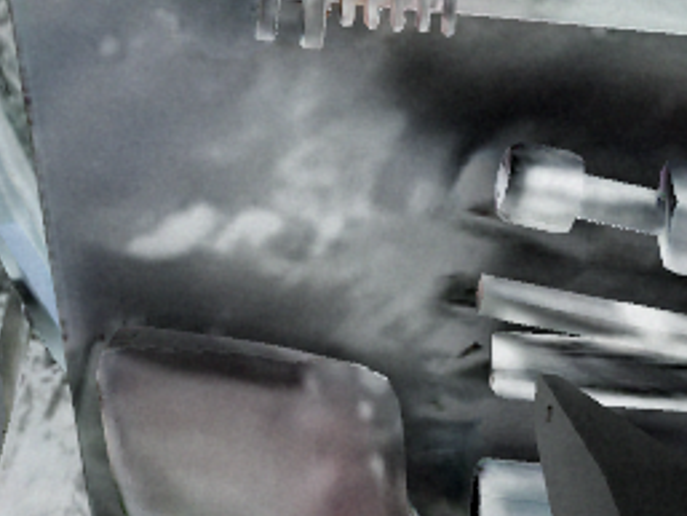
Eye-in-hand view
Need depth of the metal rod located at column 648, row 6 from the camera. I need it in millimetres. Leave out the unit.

236

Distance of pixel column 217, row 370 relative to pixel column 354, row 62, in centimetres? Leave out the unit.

6.9

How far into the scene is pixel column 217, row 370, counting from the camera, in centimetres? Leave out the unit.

29.2

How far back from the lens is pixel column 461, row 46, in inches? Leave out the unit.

10.3

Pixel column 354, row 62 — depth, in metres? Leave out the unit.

0.265

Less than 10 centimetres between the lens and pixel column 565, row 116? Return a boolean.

false

